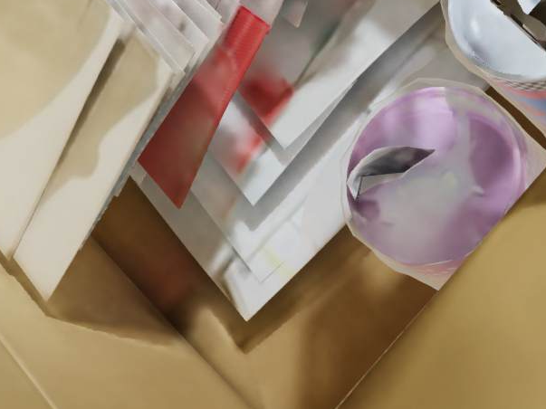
- What's the distance to the point at (527, 299) from the camera position? A rough figure will do.
- 17 inches
- The point at (482, 314) from the point at (259, 57), distance? A rough figure will do.
- 9 inches
- Distance of the point at (522, 25) from the lens? A rough figure will do.
- 16 inches
